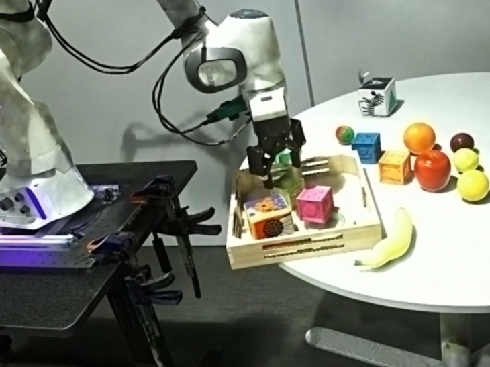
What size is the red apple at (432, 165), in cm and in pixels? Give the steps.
Real size ≈ 8.2 cm
Opposite edges: (432, 149), (432, 190)
Size in the image = 190 - 149 = 41 px
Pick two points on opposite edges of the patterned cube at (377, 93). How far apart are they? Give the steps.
Real size ≈ 10.3 cm
Opposite edges: (376, 116), (378, 77)
Size in the image = √((378 - 376)² + (116 - 77)²) = 39 px
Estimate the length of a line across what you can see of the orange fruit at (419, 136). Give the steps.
Real size ≈ 7.0 cm
Opposite edges: (408, 149), (430, 126)
Size in the image = √((430 - 408)² + (149 - 126)²) = 32 px
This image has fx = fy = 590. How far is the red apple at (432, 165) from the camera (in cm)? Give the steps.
Depth = focal length × real size / size in the image = 590 × 8.2 / 41 = 118.0 cm
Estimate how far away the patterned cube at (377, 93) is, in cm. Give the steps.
Depth = focal length × real size / size in the image = 590 × 10.3 / 39 = 155.8 cm
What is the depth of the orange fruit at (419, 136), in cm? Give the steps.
Depth = focal length × real size / size in the image = 590 × 7.0 / 32 = 129.1 cm
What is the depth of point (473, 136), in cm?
136.4
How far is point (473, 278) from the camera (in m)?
0.953
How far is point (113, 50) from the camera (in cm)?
209.5
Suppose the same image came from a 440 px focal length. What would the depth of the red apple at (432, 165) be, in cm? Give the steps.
Depth = focal length × real size / size in the image = 440 × 8.2 / 41 = 88.0 cm
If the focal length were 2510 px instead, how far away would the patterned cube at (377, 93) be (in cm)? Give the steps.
Depth = focal length × real size / size in the image = 2510 × 10.3 / 39 = 662.9 cm
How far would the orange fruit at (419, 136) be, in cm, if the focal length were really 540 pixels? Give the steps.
Depth = focal length × real size / size in the image = 540 × 7.0 / 32 = 118.1 cm
